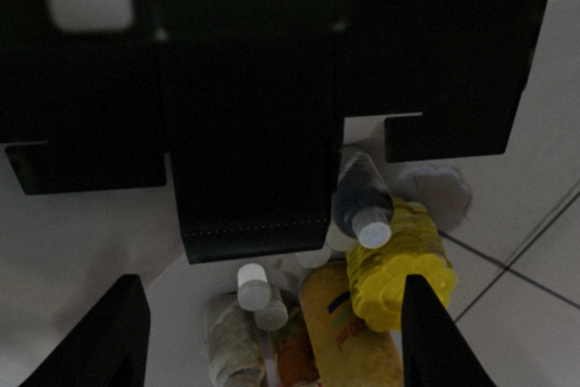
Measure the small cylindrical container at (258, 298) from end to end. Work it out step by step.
Actual span ≈ 4.2 cm
Edges: (253, 264), (255, 311)
Span in the image = √((255 - 253)² + (311 - 264)²) = 47 px
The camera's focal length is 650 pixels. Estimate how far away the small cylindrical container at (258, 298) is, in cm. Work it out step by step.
Depth = focal length × actual span / span in the image = 650 × 4.2 / 47 = 58.1 cm
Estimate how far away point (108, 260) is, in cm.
17.7
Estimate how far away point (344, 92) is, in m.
0.13
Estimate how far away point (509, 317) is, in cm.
69.5
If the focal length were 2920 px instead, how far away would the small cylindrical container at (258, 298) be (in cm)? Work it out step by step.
Depth = focal length × actual span / span in the image = 2920 × 4.2 / 47 = 260.9 cm
